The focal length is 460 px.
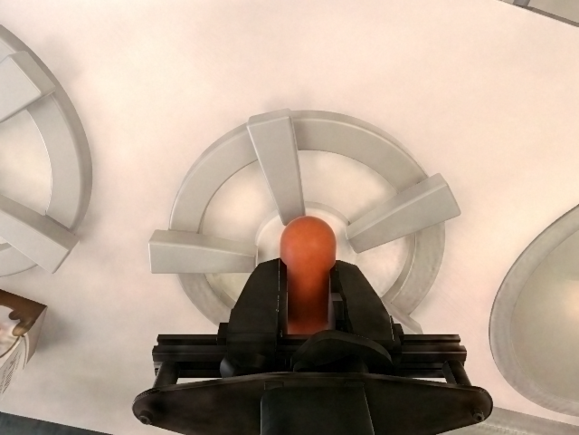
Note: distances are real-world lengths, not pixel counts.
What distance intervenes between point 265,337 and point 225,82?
108 mm

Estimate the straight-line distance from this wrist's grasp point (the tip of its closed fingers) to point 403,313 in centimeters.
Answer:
6.8

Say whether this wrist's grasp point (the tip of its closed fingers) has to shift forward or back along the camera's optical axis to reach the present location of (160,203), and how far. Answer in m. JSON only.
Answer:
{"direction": "forward", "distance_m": 0.029}

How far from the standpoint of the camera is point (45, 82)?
177mm

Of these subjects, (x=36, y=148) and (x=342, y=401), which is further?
(x=36, y=148)

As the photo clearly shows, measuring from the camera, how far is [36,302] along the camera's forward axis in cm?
24.7

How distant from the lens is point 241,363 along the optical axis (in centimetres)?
14.1

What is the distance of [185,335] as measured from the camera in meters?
0.153

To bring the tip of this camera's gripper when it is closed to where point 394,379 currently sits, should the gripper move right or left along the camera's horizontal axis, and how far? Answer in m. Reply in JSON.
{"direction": "right", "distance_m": 0.022}

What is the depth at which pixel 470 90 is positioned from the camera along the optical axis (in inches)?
7.55

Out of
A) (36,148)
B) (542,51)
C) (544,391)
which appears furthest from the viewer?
(544,391)

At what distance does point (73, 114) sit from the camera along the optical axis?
197 mm

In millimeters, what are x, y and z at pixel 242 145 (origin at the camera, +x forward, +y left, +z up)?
(196, 20, 30)

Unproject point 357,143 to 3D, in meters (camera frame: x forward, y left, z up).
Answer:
(0.194, -0.029, 0.031)

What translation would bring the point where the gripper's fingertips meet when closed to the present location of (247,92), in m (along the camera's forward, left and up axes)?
(0.004, 0.024, 0.078)

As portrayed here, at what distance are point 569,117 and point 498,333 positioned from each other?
11.7 cm

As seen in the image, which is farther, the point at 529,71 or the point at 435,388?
the point at 529,71

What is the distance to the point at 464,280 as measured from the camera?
9.30 inches

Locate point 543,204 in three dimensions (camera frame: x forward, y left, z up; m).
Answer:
(0.215, -0.118, 0.006)

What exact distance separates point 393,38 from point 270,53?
49 millimetres

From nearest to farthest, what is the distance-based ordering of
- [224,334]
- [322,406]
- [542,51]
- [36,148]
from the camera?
[322,406] < [224,334] < [542,51] < [36,148]

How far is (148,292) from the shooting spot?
244 millimetres

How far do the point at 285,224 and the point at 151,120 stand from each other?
73 millimetres

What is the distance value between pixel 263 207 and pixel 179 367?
8.9 centimetres

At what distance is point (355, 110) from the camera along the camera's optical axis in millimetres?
197

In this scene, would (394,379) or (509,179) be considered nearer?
(394,379)

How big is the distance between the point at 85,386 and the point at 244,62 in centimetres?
21.4
